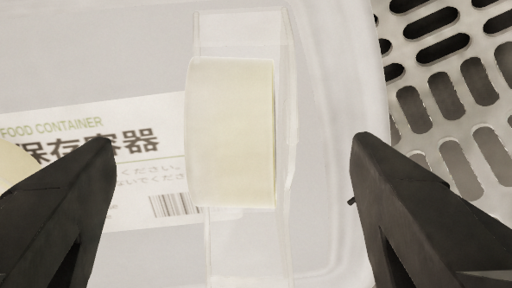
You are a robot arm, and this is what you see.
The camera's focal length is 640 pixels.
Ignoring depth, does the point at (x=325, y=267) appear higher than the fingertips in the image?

no

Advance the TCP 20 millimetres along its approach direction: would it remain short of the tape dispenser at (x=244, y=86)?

no

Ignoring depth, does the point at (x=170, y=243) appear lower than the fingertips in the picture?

yes

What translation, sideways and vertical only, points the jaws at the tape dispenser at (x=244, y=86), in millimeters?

right: 3 millimetres, then up: 18 millimetres

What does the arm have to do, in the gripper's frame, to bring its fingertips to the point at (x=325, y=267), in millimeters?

right: 32 millimetres, then down: 74 millimetres, then forward: 47 millimetres

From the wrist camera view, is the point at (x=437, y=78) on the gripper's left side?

no

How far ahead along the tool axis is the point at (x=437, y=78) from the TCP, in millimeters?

133 millimetres

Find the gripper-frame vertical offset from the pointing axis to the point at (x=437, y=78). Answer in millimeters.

down: 42 millimetres

